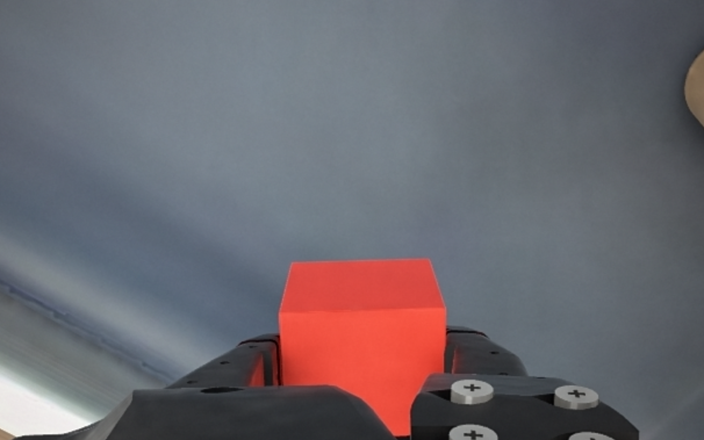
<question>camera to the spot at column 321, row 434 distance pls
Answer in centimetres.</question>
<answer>6.5 centimetres.</answer>
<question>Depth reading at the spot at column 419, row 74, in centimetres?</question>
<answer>21.5 centimetres.</answer>
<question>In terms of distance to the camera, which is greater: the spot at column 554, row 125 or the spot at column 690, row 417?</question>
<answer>The spot at column 690, row 417.</answer>
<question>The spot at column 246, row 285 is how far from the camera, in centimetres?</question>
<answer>24.6 centimetres.</answer>
